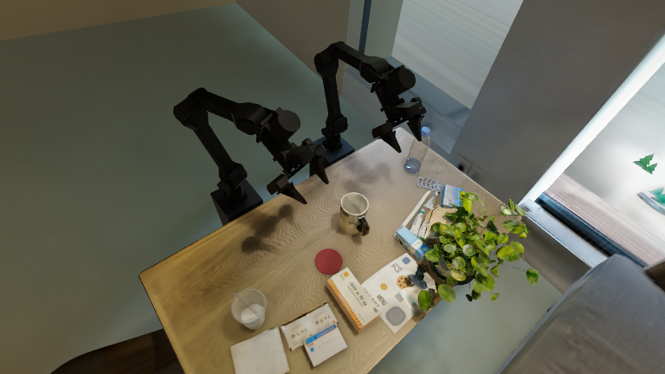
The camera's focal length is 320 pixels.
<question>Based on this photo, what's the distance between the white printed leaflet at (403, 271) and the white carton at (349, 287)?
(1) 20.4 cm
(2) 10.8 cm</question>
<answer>(1) 20.4 cm</answer>
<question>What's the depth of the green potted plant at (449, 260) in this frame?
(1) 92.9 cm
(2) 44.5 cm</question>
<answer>(1) 92.9 cm</answer>
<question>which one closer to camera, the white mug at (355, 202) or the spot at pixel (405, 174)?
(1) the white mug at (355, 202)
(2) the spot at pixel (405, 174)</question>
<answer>(1) the white mug at (355, 202)</answer>
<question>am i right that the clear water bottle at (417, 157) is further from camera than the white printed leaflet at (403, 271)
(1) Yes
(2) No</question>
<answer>(1) Yes</answer>
